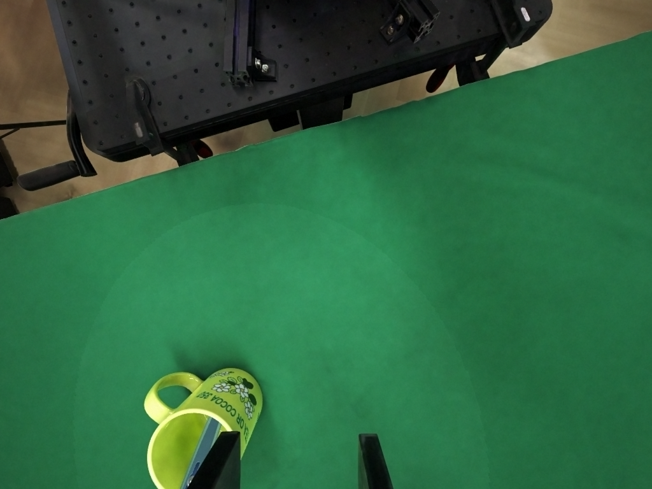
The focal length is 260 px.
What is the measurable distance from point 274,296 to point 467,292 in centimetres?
25.4

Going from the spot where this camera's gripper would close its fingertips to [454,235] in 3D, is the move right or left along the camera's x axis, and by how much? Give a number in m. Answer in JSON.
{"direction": "right", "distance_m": 0.181}

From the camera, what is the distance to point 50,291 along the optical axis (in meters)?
0.34

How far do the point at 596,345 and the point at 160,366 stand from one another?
57.0cm

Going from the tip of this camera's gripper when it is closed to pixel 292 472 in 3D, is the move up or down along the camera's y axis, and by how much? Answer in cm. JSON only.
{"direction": "down", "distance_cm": 20.8}

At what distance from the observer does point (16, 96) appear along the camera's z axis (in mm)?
1126

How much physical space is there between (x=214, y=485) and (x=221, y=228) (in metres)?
0.31

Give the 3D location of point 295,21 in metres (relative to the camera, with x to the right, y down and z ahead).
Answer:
(-0.042, -0.313, 0.360)

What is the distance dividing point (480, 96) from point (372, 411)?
0.45 m

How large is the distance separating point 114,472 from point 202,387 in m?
0.19

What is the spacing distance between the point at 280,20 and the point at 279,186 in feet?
0.77

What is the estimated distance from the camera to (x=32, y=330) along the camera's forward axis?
34.0 cm

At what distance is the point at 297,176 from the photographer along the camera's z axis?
349 millimetres

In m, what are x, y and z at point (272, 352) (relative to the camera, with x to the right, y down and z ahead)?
(-0.070, 0.142, 0.336)

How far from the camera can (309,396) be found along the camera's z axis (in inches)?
13.11

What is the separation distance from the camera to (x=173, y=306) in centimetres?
34.1

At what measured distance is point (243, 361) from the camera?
13.23 inches

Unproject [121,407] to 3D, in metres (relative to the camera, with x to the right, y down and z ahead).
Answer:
(-0.267, 0.212, 0.334)

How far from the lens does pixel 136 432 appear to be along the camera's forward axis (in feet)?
1.09

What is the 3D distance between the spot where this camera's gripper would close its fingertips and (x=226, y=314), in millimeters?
272

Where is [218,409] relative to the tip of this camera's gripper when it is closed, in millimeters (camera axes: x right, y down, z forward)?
(-95, 81, 153)

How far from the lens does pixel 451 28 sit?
0.35 meters
